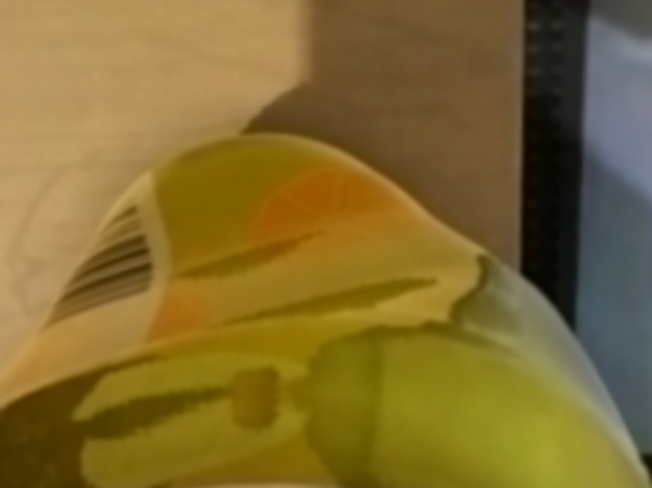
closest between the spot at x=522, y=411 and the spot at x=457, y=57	The spot at x=522, y=411.
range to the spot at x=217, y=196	5.2 inches.
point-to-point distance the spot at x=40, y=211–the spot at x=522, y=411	5.7 inches.
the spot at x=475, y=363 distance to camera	2.3 inches.
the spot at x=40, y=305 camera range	7.3 inches.
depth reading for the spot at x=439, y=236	4.1 inches.
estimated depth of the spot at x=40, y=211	7.1 inches.
